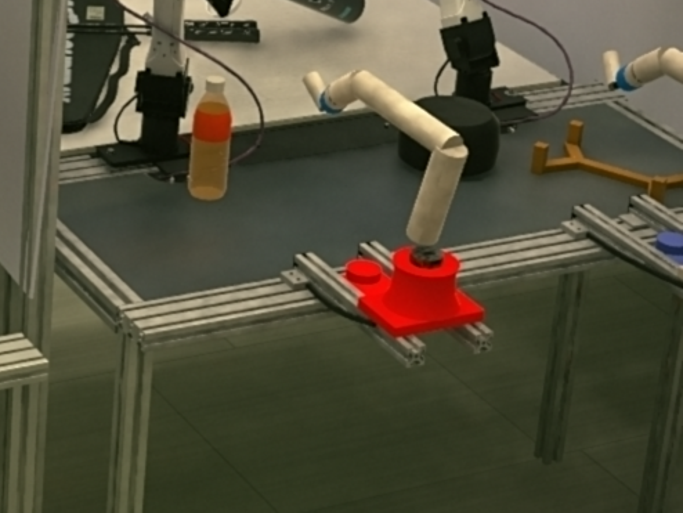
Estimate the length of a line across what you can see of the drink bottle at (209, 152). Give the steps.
True size ≈ 19.7 cm
Edge pixels: (205, 198), (216, 76)
Size in pixels = √((216 - 205)² + (198 - 76)²) = 122 px
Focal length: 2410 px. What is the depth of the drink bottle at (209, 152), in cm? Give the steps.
Depth = focal length × true size / size in pixels = 2410 × 19.7 / 122 = 389.2 cm
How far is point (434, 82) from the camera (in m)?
4.17
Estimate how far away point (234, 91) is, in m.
4.21
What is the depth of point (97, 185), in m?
3.81
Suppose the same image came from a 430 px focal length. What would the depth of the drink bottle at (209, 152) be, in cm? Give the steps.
Depth = focal length × true size / size in pixels = 430 × 19.7 / 122 = 69.4 cm
